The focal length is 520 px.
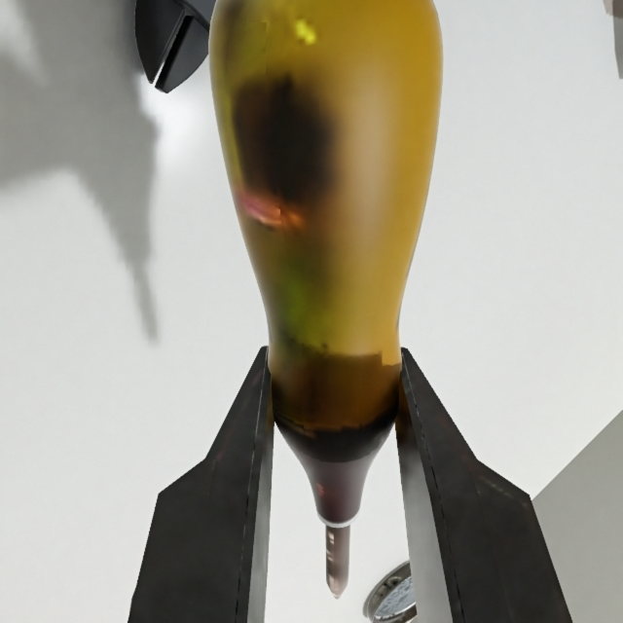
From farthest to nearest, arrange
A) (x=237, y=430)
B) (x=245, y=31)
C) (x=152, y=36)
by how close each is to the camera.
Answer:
(x=152, y=36)
(x=237, y=430)
(x=245, y=31)

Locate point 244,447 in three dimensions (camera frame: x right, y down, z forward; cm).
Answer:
(-0.9, 1.9, 7.1)

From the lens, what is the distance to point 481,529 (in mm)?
61

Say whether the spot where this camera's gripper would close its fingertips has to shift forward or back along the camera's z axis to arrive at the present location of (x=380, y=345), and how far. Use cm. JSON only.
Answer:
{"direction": "back", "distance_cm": 1.9}

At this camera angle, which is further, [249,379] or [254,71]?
[249,379]

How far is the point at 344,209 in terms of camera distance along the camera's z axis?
0.061 metres

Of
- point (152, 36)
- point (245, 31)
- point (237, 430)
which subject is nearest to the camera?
point (245, 31)

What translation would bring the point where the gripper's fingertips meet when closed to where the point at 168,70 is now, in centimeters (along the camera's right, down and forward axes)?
(-3.9, -6.6, 3.0)

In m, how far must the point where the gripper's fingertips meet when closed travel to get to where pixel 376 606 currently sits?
0.331

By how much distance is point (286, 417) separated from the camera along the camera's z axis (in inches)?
3.33

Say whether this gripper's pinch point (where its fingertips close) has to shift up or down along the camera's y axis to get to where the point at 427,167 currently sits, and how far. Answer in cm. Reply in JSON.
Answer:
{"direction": "up", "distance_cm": 2.5}

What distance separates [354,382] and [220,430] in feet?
0.069

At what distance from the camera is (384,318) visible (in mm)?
75

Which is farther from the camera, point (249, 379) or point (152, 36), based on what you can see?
point (152, 36)

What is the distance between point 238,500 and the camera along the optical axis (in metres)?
0.064

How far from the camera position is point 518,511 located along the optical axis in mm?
63

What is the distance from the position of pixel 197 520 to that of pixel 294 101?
0.049 meters

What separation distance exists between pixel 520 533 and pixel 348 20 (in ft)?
0.194

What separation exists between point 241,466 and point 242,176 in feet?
0.122

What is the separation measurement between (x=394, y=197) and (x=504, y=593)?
0.150 feet

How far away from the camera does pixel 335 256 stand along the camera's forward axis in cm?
6.5

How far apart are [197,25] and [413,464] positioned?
0.113 meters

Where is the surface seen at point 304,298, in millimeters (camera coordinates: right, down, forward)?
(-1, -2, 70)

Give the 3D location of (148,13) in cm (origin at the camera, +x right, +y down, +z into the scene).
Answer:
(-3.8, -7.0, 12.3)

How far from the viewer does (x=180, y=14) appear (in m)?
0.124

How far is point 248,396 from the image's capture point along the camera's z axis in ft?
0.264
